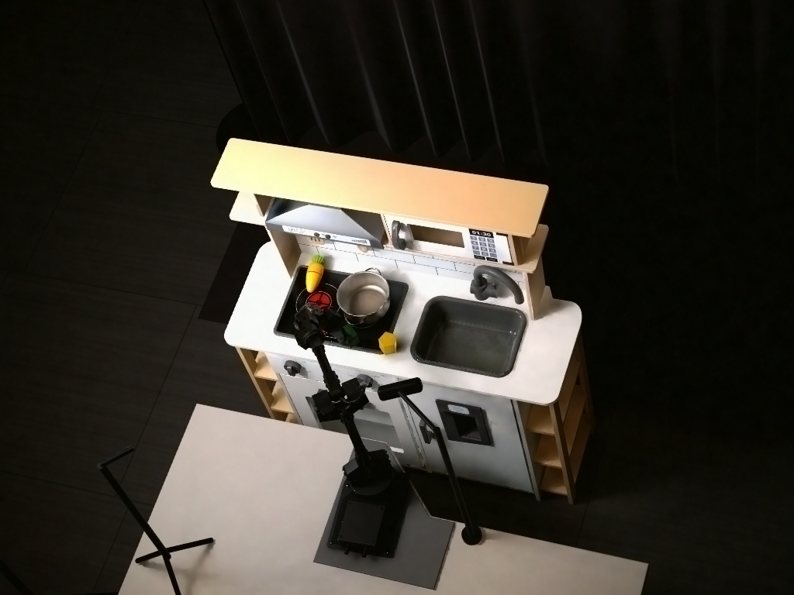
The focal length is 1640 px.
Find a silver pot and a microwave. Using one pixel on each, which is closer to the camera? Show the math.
Silver pot: at (373, 292), depth ≈ 379.6 cm
Microwave: at (488, 249), depth ≈ 342.7 cm
Depths: 342.7 < 379.6
Closer to the camera: microwave
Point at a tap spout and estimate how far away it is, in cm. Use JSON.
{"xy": [484, 269], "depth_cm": 361.7}
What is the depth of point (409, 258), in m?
3.767
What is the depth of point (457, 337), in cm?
376.5
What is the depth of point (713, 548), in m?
3.911
